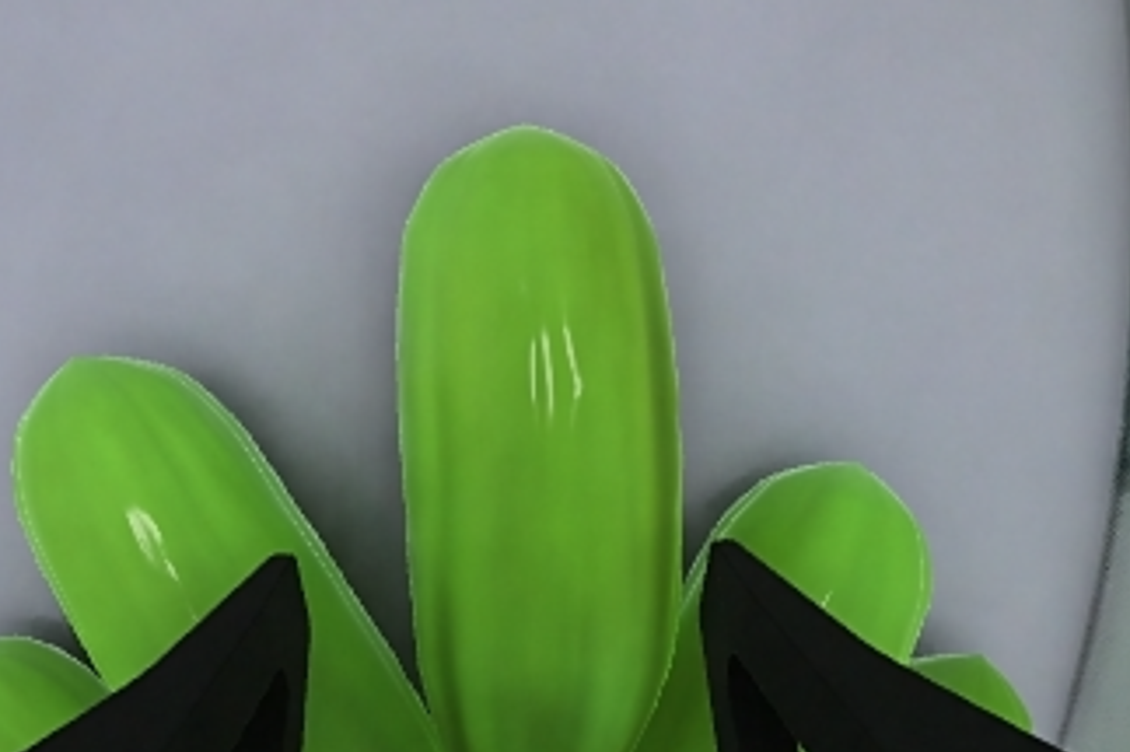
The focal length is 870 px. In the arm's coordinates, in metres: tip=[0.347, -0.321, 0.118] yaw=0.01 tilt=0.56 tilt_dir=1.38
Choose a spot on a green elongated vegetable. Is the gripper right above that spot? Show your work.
Green elongated vegetable: pixel (565, 253)
Spot straight below the gripper: (486, 557)
Gap right in the image ≈ 0.013 m
Gap up in the image ≈ 0.045 m
Image right, in the arm's axes = (cos(yaw), sin(yaw)) = (cos(0.01), sin(0.01)) = (1.000, 0.010)
Image up, in the arm's axes = (-sin(yaw), cos(yaw)) = (-0.010, 1.000)
Move = gap right × image right + gap up × image up = 0.013 × (1.000, 0.010) + 0.045 × (-0.010, 1.000) = (0.013, 0.045) m
Goal = tip + move = (0.347, -0.321) + (0.013, 0.045) = (0.360, -0.276) m
Distance to move = √(0.013² + 0.045²) = 0.047 m
Lined up (within 0.02 m)? 0.047 ≥ 0.02, so no
